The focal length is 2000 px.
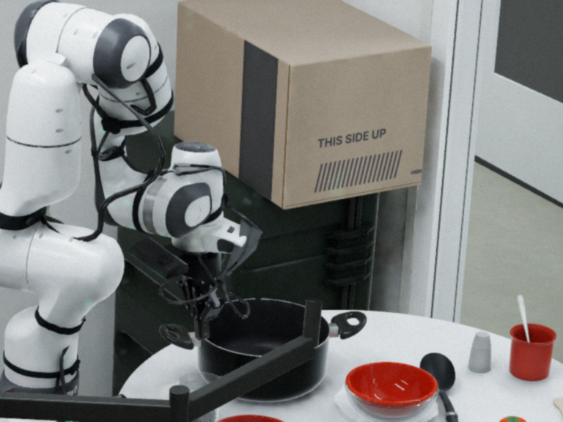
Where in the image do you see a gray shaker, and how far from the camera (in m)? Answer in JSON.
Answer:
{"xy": [479, 343], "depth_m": 3.745}

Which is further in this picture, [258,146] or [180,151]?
[258,146]

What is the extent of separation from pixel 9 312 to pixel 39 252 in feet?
5.28

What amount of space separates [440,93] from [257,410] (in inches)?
33.58

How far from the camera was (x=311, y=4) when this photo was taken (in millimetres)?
4200

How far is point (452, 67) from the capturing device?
4.05m

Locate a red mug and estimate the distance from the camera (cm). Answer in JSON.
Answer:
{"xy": [534, 358], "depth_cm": 371.4}

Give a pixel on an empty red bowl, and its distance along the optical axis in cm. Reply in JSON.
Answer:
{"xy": [376, 377], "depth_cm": 362.6}

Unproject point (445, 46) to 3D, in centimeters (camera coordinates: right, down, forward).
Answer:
(33.0, -33.2, 402.7)

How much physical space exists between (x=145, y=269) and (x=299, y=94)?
73.3 centimetres

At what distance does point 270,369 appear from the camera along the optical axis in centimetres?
262.3

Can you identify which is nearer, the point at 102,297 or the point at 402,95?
the point at 102,297

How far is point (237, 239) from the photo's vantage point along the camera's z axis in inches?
130.86

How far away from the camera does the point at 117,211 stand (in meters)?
3.26

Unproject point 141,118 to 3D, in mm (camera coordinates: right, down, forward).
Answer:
(-202, -134, 2886)

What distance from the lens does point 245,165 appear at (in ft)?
13.22

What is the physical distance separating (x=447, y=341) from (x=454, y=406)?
270 millimetres

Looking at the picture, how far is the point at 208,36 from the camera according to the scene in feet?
13.38

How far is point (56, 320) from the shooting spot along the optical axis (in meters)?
2.99

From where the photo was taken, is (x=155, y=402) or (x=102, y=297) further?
(x=102, y=297)
